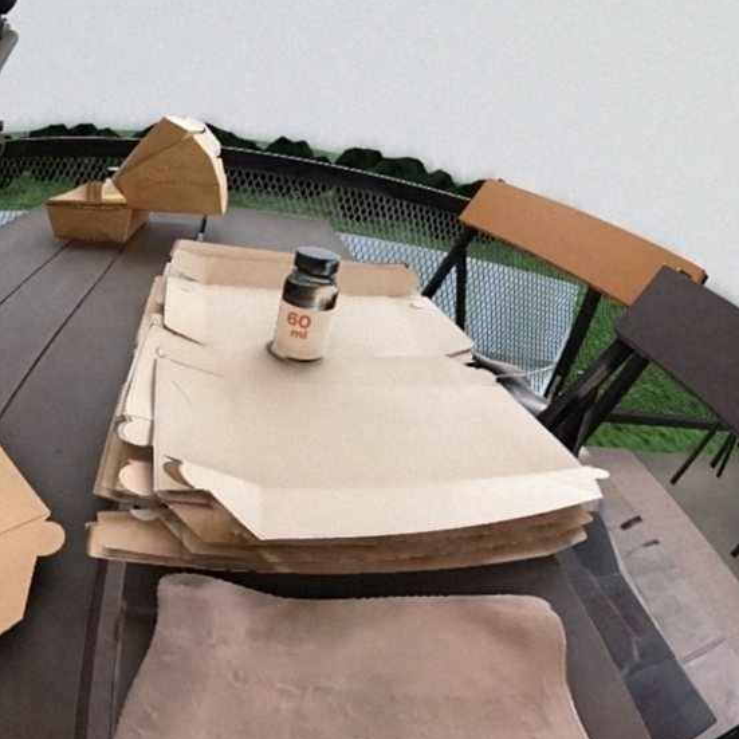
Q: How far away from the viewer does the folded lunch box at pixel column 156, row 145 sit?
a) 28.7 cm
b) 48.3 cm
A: b
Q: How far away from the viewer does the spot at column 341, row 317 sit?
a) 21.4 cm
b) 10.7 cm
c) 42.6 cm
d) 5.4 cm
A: c
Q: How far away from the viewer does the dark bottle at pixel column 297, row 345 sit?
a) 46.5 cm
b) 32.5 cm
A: b
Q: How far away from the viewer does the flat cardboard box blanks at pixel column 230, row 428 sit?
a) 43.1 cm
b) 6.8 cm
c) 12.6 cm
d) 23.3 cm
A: d
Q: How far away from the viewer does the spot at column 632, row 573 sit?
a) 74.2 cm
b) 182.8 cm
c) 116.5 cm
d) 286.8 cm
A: c
